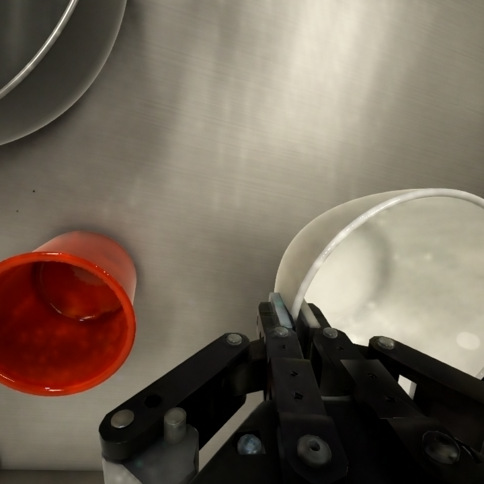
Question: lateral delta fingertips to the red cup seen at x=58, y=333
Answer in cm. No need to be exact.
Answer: 16 centimeters left

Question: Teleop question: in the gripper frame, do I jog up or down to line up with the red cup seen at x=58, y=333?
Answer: down

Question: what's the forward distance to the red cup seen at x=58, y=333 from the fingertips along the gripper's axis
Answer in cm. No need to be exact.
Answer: 6 centimeters

